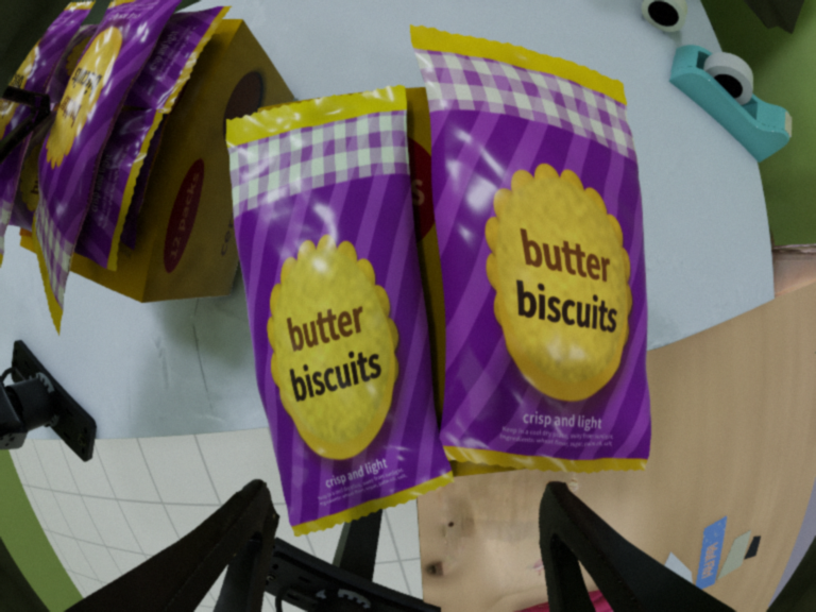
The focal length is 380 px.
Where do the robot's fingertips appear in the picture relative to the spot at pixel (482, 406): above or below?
below

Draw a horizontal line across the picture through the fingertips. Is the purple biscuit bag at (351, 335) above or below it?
above

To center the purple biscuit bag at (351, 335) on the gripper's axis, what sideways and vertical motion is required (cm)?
1.9 cm to the left, then 2.6 cm up

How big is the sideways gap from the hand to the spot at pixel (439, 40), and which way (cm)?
1.3 cm to the right

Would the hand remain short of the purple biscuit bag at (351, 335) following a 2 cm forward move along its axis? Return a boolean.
true

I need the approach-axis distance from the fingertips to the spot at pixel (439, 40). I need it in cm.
10.4 cm

